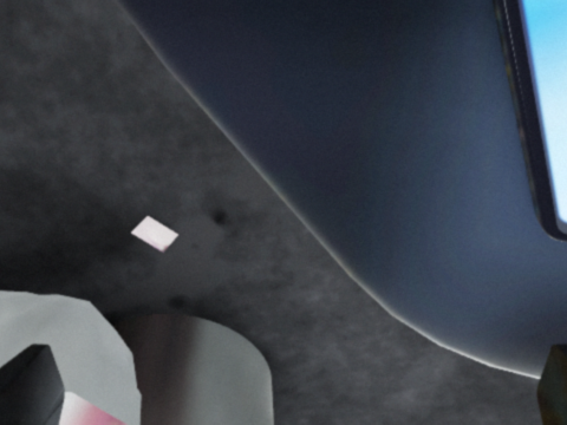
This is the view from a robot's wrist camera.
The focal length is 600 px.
1. Compare the depth of the point at 106,348 and the point at 204,424. Which is farther?
point at 204,424
2. Compare the depth of the paper scrap near 154,237 and the point at 521,226. Which is farther?
paper scrap near 154,237
3. Compare the depth of the point at 19,424 and the point at 147,1. Which is farther?
point at 147,1
4. How far would I have to move to get from the point at 366,191 to the paper scrap near 154,237 in a straight line (cm)?
54.8
5. Compute the depth of the point at 366,191 in camera coordinates. (Unit: cm)
20.6
6. camera to the point at 266,148 distance pls
(Unit: cm)
20.0
7. The point at 106,348 is how far from the point at 266,148 (cm)?
43.5
